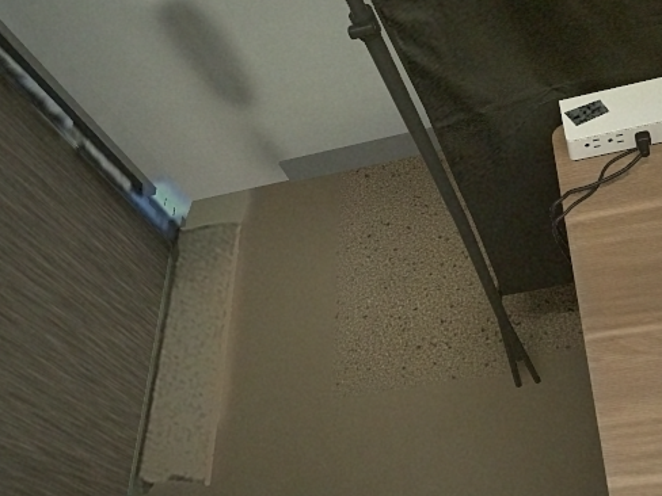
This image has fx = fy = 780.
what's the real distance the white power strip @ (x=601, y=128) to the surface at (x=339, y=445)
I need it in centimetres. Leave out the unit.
114.8
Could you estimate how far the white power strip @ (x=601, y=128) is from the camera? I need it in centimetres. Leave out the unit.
98.6
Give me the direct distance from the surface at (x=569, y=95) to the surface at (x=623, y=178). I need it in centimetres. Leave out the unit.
13.6
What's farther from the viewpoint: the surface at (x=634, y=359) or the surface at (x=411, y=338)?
surface at (x=411, y=338)
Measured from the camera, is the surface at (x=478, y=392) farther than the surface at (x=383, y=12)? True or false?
true
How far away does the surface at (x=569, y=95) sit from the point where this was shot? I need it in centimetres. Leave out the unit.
103.1
